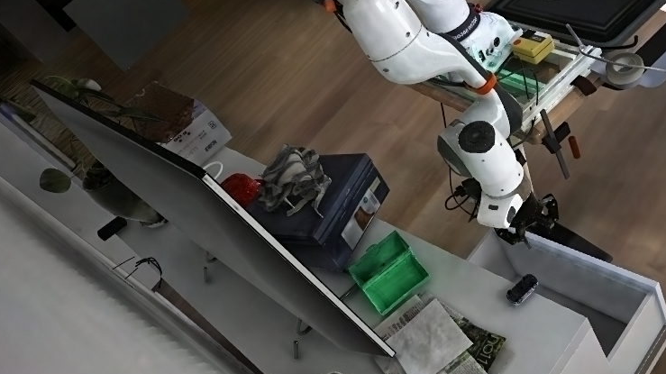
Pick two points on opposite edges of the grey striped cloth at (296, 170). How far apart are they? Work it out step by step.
Physical size: about 18.6 cm
Edges: (287, 215), (301, 146)
Apparent size = sqrt((301 - 287)^2 + (215 - 146)^2) = 70 px
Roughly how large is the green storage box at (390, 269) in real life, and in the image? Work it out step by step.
Physical size: about 13.8 cm
Edges: (363, 291), (412, 253)
Apparent size = sqrt((412 - 363)^2 + (291 - 253)^2) = 62 px
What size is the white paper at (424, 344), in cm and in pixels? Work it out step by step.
Physical size: about 13.4 cm
Edges: (401, 364), (454, 321)
Apparent size = sqrt((454 - 401)^2 + (364 - 321)^2) = 68 px
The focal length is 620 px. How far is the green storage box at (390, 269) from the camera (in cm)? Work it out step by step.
Depth = focal length * physical size / apparent size = 620 * 13.8 / 62 = 138.0 cm
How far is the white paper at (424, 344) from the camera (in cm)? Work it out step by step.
Depth = focal length * physical size / apparent size = 620 * 13.4 / 68 = 122.2 cm
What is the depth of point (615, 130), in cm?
226.4
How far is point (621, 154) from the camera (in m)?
2.18
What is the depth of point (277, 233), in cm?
146.9
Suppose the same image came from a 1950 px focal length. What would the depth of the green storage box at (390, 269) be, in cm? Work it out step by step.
Depth = focal length * physical size / apparent size = 1950 * 13.8 / 62 = 434.0 cm
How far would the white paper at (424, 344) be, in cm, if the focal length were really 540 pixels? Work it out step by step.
Depth = focal length * physical size / apparent size = 540 * 13.4 / 68 = 106.4 cm
